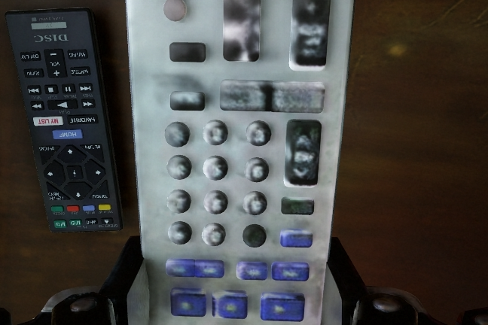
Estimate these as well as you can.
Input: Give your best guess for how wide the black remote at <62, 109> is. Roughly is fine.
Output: Approximately 0.05 m.
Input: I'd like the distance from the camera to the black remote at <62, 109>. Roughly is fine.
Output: About 0.27 m from the camera.
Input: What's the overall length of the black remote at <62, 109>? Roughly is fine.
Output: Maybe 0.13 m.
